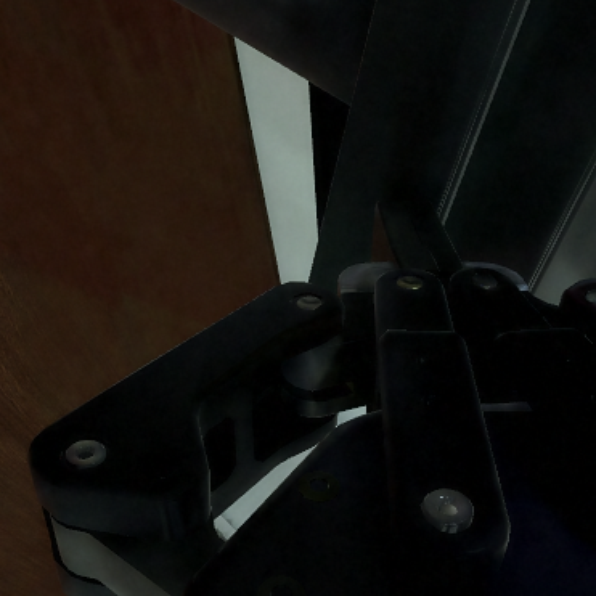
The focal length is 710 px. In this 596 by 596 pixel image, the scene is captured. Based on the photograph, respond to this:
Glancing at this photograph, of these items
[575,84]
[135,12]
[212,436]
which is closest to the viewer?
[212,436]

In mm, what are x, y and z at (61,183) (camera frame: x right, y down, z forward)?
(-442, -211, 1325)

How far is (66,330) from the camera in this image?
1546 mm

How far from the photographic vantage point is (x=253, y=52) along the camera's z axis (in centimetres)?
142.3

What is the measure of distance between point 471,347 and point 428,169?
0.058m

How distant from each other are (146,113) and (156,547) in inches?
54.60

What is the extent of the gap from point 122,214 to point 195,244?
0.267 meters

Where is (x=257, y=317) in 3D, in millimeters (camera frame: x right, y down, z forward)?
(-7, 3, 115)

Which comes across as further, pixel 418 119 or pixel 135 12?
pixel 135 12

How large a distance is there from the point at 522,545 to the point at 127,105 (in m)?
1.366

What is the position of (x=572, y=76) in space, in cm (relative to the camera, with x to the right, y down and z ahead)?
(5.4, -4.4, 14.8)

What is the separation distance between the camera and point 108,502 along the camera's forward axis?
82 mm

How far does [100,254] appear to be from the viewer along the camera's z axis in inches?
59.00

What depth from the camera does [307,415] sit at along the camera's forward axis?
0.125m

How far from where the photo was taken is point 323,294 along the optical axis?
0.121 meters

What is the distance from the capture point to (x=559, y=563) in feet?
0.250

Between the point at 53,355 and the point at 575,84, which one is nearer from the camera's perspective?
the point at 575,84

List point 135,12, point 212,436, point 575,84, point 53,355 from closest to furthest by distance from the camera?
point 212,436, point 575,84, point 135,12, point 53,355

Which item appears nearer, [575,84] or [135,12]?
[575,84]

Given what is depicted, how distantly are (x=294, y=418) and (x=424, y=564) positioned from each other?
58 millimetres

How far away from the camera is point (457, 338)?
10.2cm

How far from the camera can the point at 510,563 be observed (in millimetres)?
76

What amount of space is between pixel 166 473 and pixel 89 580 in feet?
0.067
